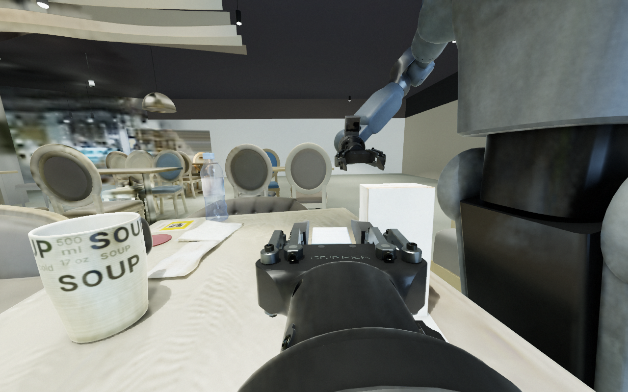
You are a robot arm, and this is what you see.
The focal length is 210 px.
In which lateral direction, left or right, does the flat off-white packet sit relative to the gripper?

left

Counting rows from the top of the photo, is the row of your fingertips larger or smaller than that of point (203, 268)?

smaller

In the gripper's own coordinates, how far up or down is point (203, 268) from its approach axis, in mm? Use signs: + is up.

-130

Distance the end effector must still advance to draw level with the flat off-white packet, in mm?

137

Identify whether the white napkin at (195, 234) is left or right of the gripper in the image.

left

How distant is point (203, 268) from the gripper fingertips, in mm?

294

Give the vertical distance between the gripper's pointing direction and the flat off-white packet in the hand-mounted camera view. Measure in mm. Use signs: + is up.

-121

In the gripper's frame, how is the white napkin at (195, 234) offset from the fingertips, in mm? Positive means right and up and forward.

[-326, -118, 285]

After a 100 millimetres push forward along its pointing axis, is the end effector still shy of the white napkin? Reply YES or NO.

YES

